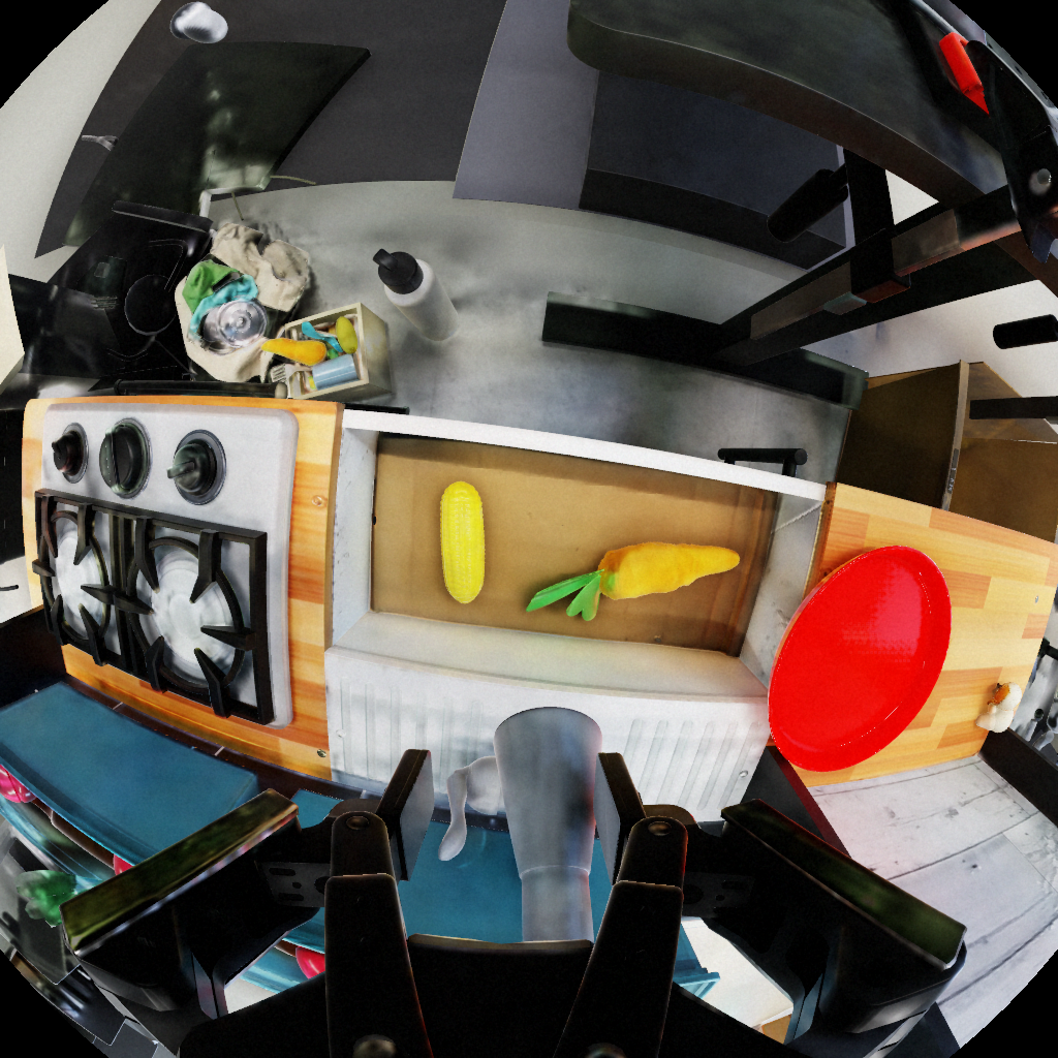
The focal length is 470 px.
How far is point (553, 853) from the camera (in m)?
0.11
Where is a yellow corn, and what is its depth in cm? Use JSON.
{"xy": [454, 529], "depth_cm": 32.9}
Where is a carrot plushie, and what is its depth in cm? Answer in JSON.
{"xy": [681, 561], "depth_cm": 33.2}
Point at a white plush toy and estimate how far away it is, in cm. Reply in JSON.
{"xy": [998, 716], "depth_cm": 27.0}
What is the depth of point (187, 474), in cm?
23.6
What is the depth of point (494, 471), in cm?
35.0
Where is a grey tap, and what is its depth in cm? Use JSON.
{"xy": [531, 744], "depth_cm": 13.5}
